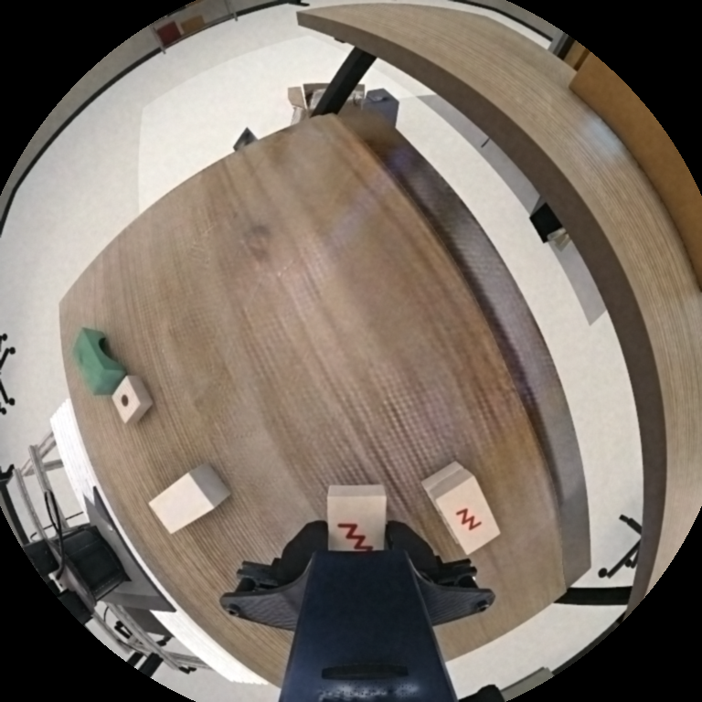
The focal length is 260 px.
Q: What's nearer the camera in this picture, the spot at (541, 191) or the spot at (466, 263)?
A: the spot at (541, 191)
B: the spot at (466, 263)
A: A
Q: i need the depth for the green arch block @ (104, 381)
A: 6.3 cm
B: 9.9 cm
C: 15.5 cm
D: 4.0 cm
A: C
Q: Out of the spot at (382, 602) and the square wooden block @ (133, 399), which is closer in?
A: the spot at (382, 602)
B: the square wooden block @ (133, 399)
A: A
